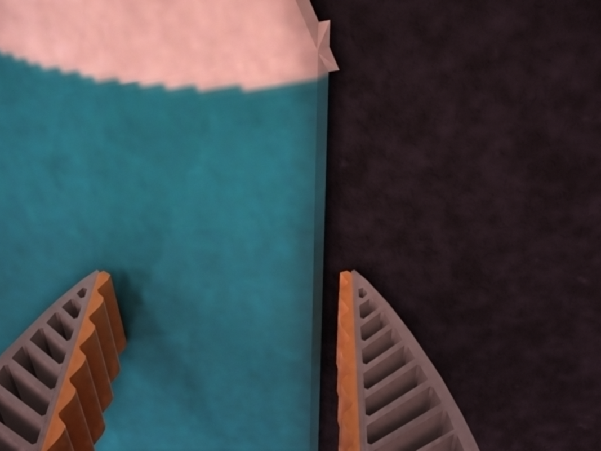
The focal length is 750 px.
Question: How much distance lies between the point at (115, 343) and the point at (145, 273), point to point, in mm?
Answer: That's roughly 12 mm.

Question: Who's farther from the camera here, the point at (295, 12) or the point at (115, 343)?
Answer: The point at (115, 343), by depth.

Question: Guess how far the point at (181, 246) is from the lens. Report lengths in mm.
Answer: Somewhere near 110 mm.

